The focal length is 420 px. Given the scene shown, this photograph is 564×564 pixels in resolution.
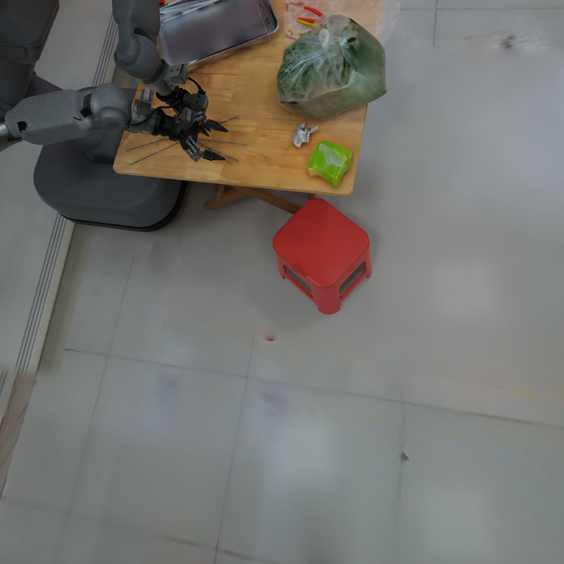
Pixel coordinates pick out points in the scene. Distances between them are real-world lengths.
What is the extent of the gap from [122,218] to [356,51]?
108.7 cm

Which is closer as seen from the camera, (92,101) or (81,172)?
(92,101)

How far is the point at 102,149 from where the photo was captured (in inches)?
62.98

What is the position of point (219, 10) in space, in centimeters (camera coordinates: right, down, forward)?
(-21.7, -94.1, 145.6)

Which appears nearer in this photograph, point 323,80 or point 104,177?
point 323,80

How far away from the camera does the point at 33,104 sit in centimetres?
100.8

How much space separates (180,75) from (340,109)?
1.493 feet

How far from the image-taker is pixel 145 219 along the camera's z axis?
1.715m

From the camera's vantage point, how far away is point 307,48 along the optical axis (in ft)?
3.864

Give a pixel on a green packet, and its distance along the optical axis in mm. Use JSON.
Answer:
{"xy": [327, 164], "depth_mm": 1180}

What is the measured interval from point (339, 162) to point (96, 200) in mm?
1013

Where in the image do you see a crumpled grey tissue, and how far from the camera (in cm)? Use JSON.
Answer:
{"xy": [300, 138], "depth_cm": 124.4}

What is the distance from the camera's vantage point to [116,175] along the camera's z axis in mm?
1656

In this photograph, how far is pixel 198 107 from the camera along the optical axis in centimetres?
112.6

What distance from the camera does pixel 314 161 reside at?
46.98 inches

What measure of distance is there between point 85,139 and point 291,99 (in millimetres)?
849

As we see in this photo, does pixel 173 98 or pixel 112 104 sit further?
pixel 173 98

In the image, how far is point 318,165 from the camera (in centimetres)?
119.4

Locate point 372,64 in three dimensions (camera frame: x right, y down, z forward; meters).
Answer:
(0.244, -0.585, 1.132)
